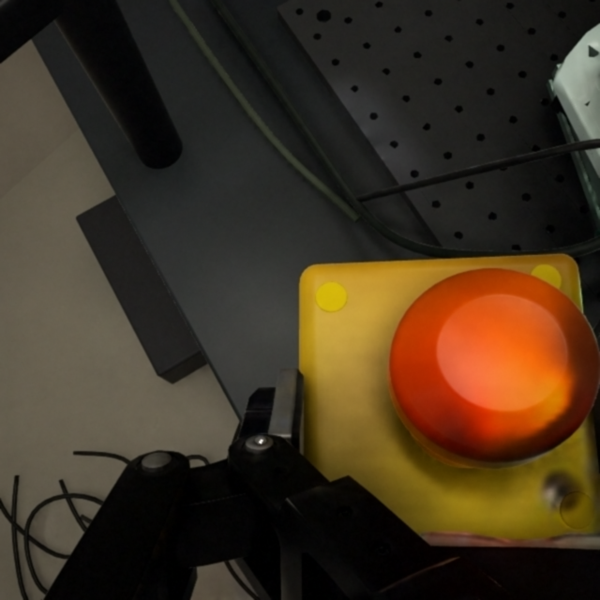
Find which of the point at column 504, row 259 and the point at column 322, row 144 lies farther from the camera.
The point at column 322, row 144 is the more distant one.
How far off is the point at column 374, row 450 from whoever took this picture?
14.4 centimetres or so.
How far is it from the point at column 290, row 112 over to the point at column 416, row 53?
About 10.1 centimetres apart.
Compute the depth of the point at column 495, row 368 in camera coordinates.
The camera is 10.9 centimetres from the point at column 495, row 368.
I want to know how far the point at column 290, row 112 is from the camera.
40.7 centimetres or so.
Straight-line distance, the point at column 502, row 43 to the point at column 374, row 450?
My estimate is 36.9 centimetres.
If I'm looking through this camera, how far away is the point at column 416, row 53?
The point at column 416, row 53 sits about 42.3 centimetres away.
